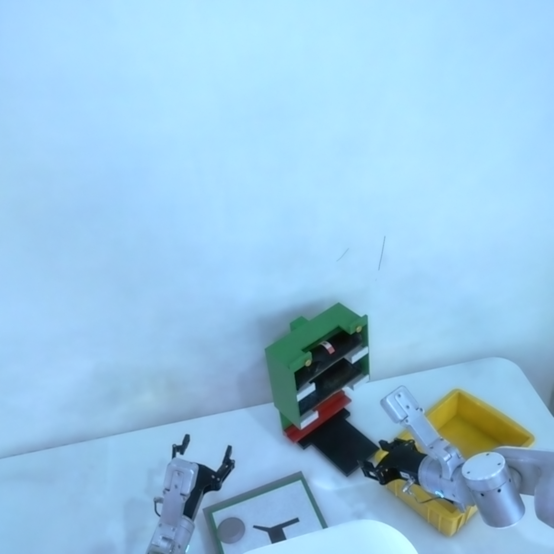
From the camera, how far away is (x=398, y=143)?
1.063 meters

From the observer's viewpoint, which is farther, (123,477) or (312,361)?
(123,477)

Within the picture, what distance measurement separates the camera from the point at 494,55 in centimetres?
99.8

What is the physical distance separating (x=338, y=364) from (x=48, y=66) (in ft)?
2.358

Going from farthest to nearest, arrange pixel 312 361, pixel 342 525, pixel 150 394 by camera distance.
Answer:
pixel 150 394 > pixel 312 361 > pixel 342 525

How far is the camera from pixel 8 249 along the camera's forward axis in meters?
1.059

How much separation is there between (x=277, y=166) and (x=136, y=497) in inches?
27.34

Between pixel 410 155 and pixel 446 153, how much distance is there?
65 mm

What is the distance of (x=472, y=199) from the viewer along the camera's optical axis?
1.154 m

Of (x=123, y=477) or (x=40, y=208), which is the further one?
(x=123, y=477)

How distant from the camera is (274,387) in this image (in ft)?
3.832

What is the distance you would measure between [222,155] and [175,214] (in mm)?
133

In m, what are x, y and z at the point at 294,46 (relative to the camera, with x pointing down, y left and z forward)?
(-0.345, -0.027, 0.938)

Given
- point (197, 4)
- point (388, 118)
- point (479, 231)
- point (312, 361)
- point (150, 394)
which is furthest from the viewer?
point (150, 394)

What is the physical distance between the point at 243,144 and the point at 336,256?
0.291m

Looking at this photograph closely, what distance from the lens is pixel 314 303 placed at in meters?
1.239

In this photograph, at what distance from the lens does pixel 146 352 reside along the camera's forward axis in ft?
4.075

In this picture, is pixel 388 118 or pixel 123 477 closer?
pixel 388 118

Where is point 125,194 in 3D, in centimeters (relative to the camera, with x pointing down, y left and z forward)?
(-13.6, 25.0, 103.4)

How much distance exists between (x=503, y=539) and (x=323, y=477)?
334mm

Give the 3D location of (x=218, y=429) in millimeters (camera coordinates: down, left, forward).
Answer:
(323, 124, 1335)

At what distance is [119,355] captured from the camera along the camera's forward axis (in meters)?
1.235

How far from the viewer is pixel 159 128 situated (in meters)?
0.978
